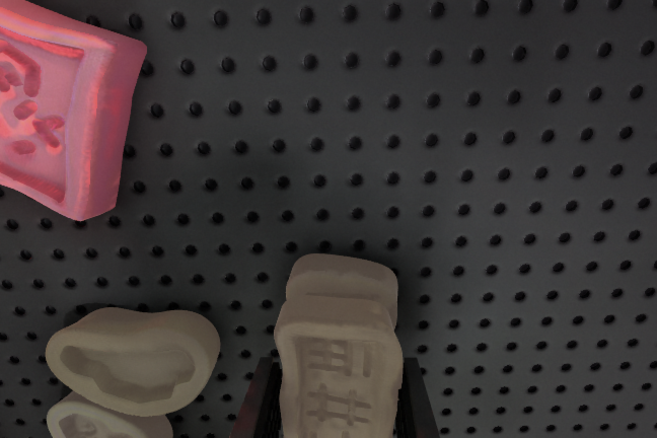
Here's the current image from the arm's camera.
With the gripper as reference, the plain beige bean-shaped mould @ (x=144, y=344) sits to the left.
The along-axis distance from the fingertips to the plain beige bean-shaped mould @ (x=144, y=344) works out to 1.7 cm.
